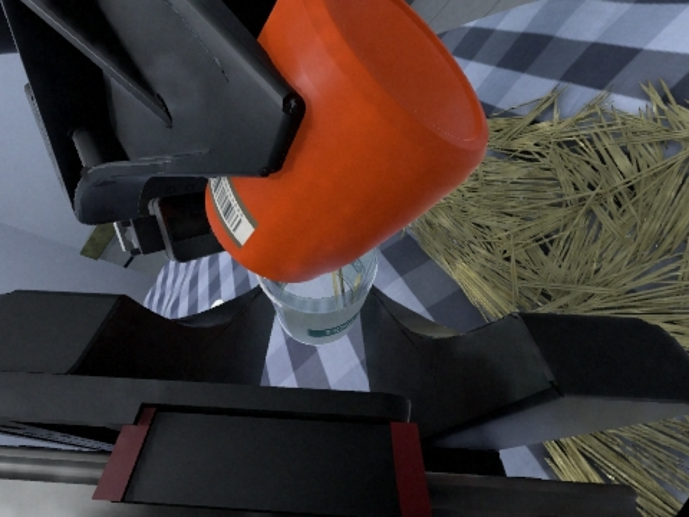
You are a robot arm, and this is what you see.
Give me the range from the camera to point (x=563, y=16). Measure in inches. approximately 12.0 in
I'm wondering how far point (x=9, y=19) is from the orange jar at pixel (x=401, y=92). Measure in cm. approximately 9.3 cm
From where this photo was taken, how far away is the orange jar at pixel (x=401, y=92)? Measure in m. approximately 0.038 m
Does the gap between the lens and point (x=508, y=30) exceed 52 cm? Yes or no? no
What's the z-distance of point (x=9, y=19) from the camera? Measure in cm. approximately 5.4 cm
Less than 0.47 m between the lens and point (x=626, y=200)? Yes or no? yes
